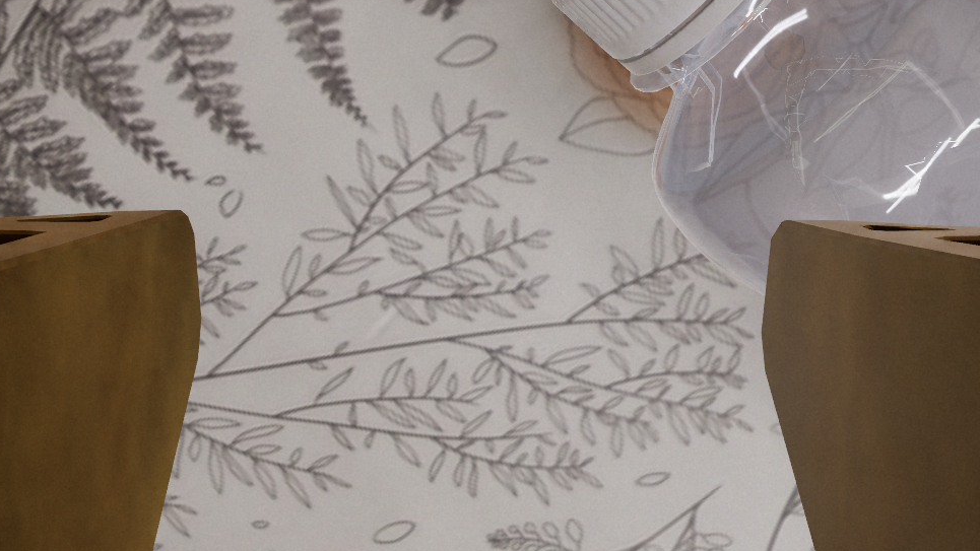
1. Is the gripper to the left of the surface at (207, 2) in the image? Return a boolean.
false
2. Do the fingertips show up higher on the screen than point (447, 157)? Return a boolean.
false
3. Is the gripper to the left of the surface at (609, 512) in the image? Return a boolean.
true
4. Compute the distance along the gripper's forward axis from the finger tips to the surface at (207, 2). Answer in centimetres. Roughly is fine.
9 centimetres
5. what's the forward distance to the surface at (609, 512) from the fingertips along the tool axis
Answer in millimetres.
79 millimetres
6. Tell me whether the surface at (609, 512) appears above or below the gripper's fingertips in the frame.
below
